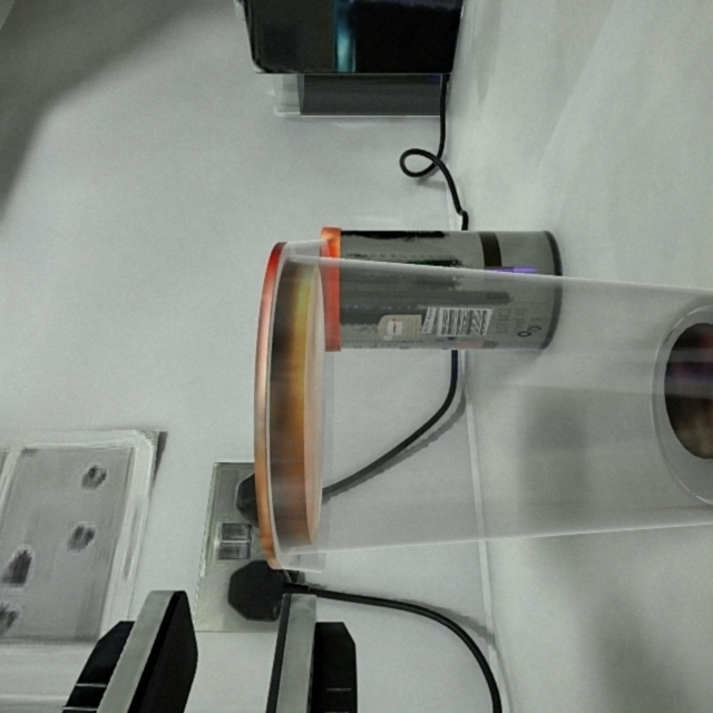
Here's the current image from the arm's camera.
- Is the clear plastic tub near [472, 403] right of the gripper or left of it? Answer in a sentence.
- Compared with the jaws, the clear plastic tub near [472, 403] is off to the right.
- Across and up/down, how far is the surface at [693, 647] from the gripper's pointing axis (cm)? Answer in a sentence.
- Aligning the claw with the surface at [693, 647] in the end effector's frame takes 14 cm to the right and 7 cm down.
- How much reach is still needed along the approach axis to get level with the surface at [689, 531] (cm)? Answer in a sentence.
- In the pointing direction, the distance still to close between the jaws and the surface at [689, 531] is 7 cm.
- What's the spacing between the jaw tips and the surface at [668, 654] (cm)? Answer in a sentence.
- The surface at [668, 654] sits 17 cm from the gripper's fingertips.
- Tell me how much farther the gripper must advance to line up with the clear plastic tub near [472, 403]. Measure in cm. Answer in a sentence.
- To be level with the clear plastic tub near [472, 403], the gripper must still advance 4 cm.
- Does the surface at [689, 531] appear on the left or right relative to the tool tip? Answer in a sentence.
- In this image, the surface at [689, 531] sits on the gripper's right.
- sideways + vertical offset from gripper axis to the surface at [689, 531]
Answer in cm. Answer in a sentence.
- To center the surface at [689, 531] on the tool axis, the gripper moves 14 cm to the right and 4 cm down.
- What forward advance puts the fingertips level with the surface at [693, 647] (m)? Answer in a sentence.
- Along where the gripper points, the separation between its tips and the surface at [693, 647] is 0.05 m.
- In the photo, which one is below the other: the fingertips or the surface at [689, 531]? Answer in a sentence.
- In the photo, the fingertips are below the surface at [689, 531].
